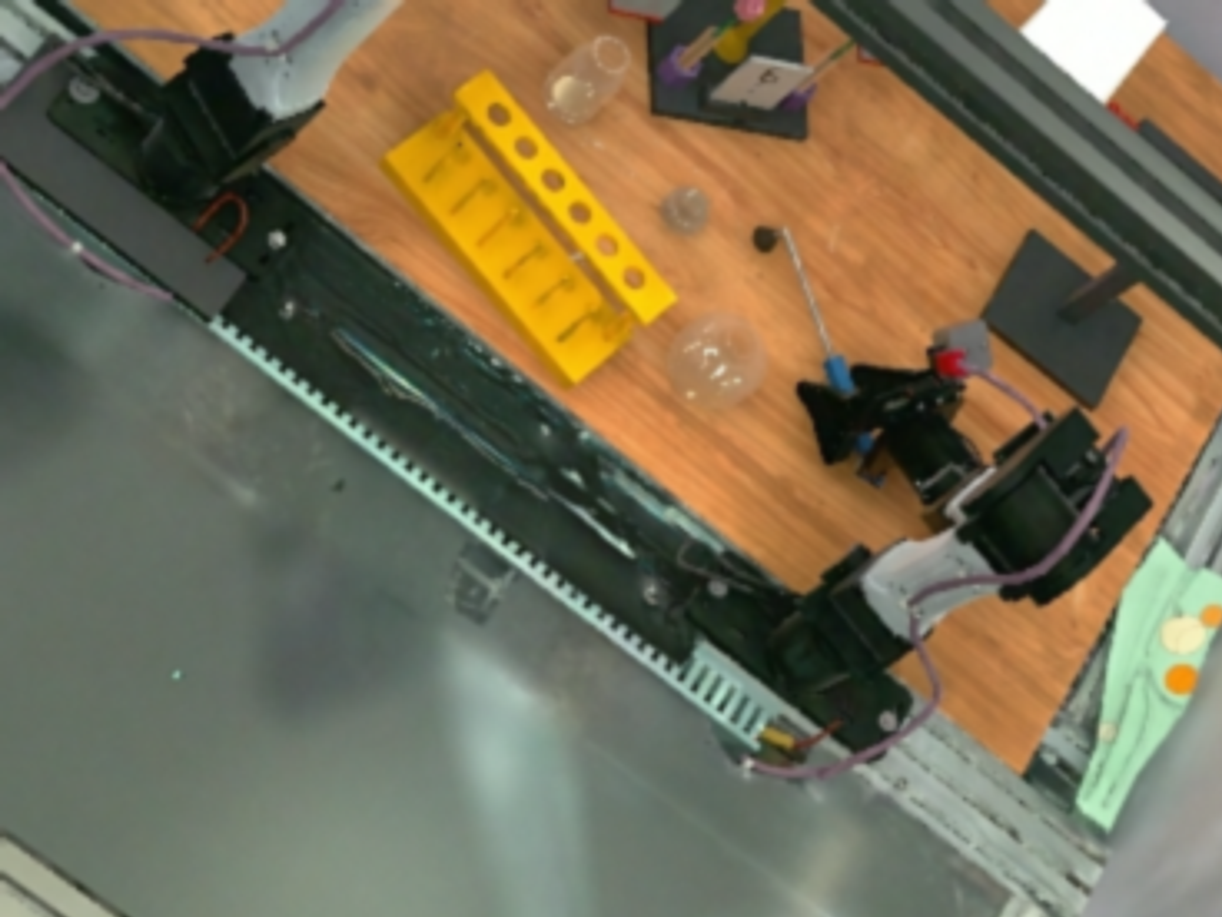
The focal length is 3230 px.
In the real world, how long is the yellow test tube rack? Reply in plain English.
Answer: The longest measurement of the yellow test tube rack is around 0.2 metres.
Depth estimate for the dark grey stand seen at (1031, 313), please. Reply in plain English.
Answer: From where the picture was taken, the dark grey stand seen at (1031, 313) is about 2.8 metres away.
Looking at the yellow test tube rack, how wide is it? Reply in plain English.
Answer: Width-wise, the yellow test tube rack comes in at 0.1 metres.
